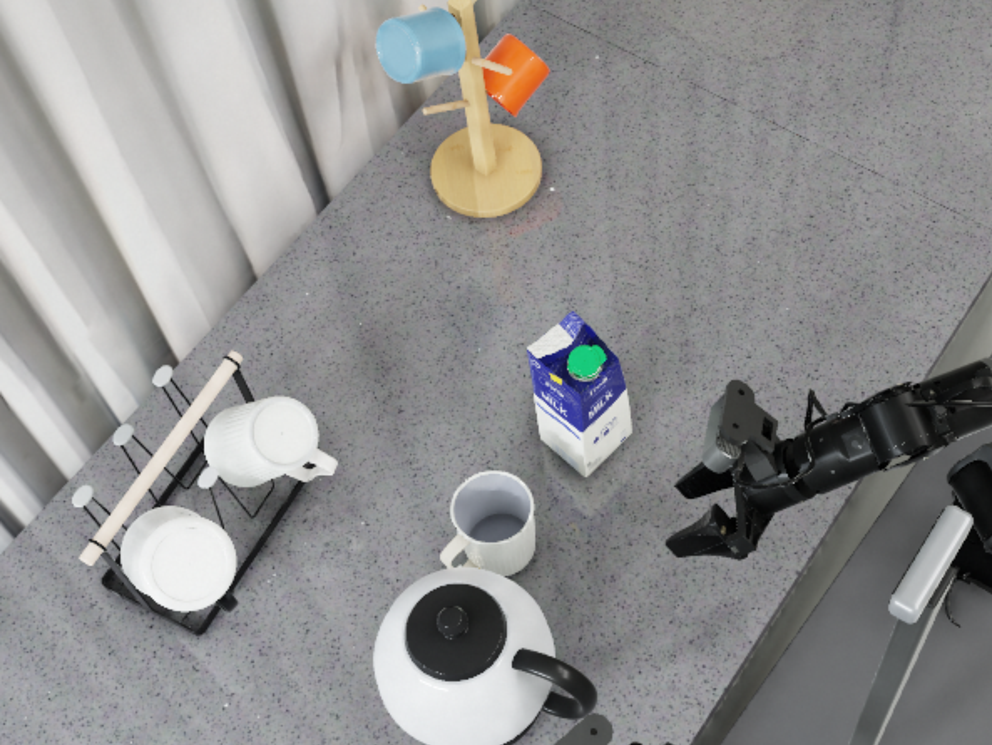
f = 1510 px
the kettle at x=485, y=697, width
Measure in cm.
17
